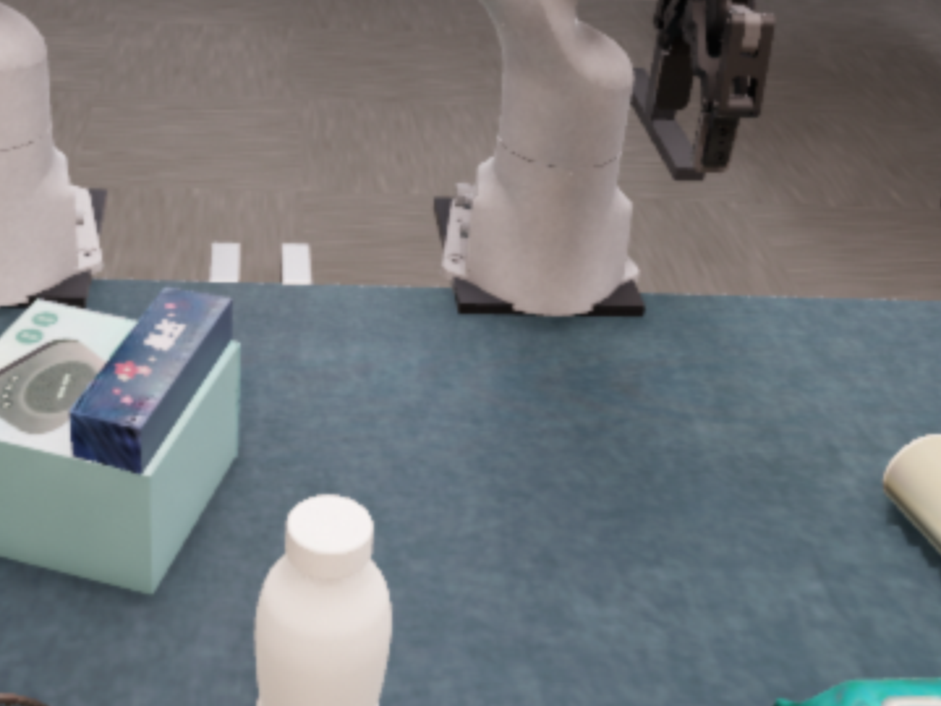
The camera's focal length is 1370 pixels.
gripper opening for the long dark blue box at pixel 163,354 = 60 mm.
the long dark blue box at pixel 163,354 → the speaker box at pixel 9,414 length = 107 mm.
